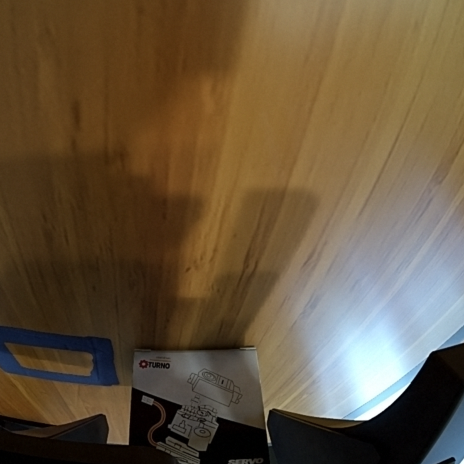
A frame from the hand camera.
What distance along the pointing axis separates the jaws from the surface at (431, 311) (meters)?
0.019 m more.

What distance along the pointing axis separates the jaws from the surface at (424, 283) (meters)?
0.008 m more.

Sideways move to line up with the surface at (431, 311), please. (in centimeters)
13.3 cm right, roughly.

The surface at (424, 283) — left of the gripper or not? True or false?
false

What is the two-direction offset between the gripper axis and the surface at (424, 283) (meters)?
The gripper should go 0.109 m right and 0.063 m up.

